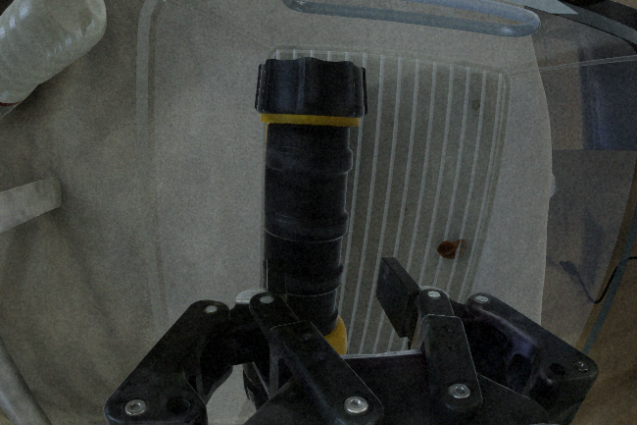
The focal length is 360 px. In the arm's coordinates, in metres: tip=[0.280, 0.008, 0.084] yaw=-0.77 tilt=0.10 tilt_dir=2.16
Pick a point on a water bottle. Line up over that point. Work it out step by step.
Water bottle: at (47, 32)
Where the gripper would land: (328, 267)
Gap right in the picture ≈ -0.156 m
Gap up in the picture ≈ 0.131 m
Picture right, in the arm's axes = (cos(yaw), sin(yaw)) = (cos(-0.77), sin(-0.77)) = (0.718, -0.696)
Picture up, in the arm's axes = (-sin(yaw), cos(yaw)) = (0.696, 0.718)
Move = gap right × picture right + gap up × picture up = -0.156 × (0.718, -0.696) + 0.131 × (0.696, 0.718) = (-0.021, 0.203) m
New position = tip + move = (0.280, 0.008) + (-0.021, 0.203) = (0.259, 0.211) m
Distance to move = √((-0.021)² + 0.203²) = 0.204 m
Already lined up (within 0.02 m)? 0.204 ≥ 0.02, so no
